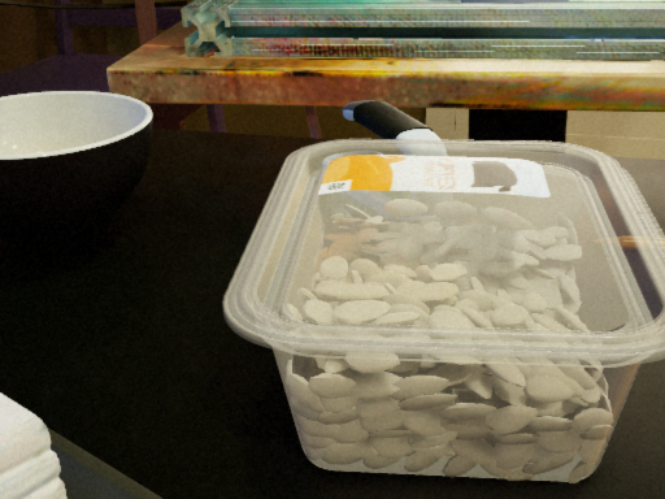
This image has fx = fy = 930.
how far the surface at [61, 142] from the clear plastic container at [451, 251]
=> 0.291 meters.
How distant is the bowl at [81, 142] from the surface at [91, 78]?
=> 1.524 meters.
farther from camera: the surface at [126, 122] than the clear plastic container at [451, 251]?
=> Yes.
